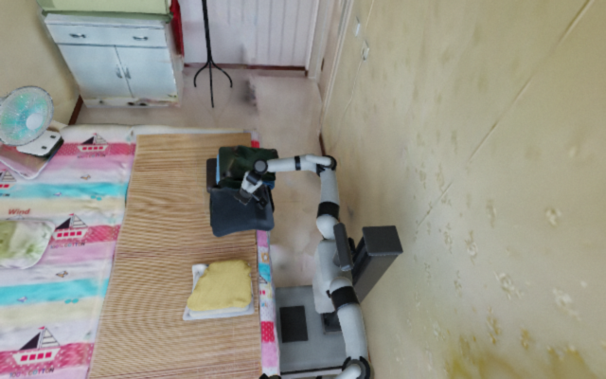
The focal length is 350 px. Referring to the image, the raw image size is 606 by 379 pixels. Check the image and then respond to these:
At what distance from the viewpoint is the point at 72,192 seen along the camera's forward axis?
1.961 metres

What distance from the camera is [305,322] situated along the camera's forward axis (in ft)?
6.668

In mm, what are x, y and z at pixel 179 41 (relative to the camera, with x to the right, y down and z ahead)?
(-997, -1196, 2804)

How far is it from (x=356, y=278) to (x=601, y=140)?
3.033 feet

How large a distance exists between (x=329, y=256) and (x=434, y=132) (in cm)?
61.9

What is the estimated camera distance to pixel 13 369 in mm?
1434

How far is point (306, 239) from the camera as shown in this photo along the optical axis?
101.60 inches

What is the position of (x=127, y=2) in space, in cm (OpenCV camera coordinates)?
(-129.3, -137.7, 255.7)

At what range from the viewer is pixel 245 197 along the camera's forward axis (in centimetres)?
157.9

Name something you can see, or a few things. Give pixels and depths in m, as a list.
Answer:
- flat pinkish slab (27,170): 1.989 m
- white cabinet (141,39): 2.606 m
- mustard yellow folded garment (230,274): 1.693 m

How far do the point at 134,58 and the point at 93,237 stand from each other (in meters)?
1.599

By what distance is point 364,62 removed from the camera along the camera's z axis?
6.652ft

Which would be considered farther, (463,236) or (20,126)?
(20,126)

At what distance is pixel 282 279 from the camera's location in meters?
2.377

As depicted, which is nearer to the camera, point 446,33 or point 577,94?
point 577,94

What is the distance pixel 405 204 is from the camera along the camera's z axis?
5.149 feet

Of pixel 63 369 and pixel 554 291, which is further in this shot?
pixel 63 369

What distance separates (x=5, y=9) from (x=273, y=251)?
226.6 cm
